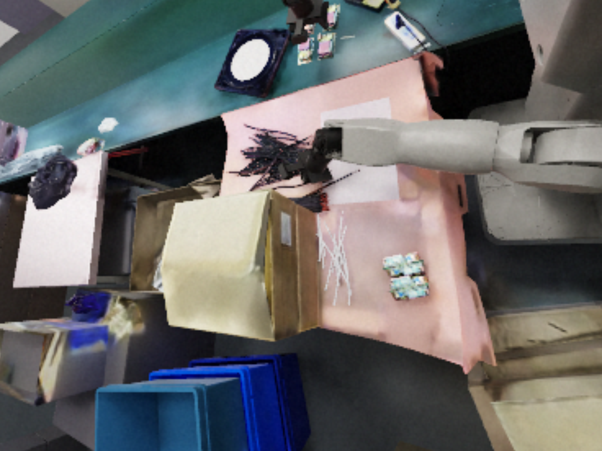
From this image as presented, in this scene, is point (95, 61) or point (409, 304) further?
point (95, 61)

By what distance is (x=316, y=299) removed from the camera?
37.29 inches

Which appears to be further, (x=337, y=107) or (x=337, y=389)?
(x=337, y=389)

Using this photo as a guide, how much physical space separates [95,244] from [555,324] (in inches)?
66.83

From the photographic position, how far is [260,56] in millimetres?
1105

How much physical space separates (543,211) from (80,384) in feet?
5.998

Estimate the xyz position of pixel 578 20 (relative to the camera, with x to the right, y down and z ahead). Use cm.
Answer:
(30.4, -24.3, 42.7)

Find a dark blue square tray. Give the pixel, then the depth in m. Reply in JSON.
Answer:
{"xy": [241, 67], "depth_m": 1.133}

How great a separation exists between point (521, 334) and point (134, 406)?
1387 millimetres

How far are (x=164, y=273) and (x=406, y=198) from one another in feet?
2.137

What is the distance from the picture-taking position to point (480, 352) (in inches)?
33.72

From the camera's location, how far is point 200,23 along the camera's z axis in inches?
51.20

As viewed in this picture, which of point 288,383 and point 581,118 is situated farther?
point 288,383

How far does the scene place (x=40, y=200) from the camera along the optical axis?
1525 mm

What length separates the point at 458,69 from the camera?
1.640m

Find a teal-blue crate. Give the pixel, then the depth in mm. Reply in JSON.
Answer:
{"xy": [156, 432], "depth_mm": 1373}

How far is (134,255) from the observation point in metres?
1.396

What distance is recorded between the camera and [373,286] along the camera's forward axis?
91.9cm

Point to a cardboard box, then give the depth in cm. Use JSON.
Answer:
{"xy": [202, 262], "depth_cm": 76.5}

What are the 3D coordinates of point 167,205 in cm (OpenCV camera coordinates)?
(-69.1, -10.8, 151.6)
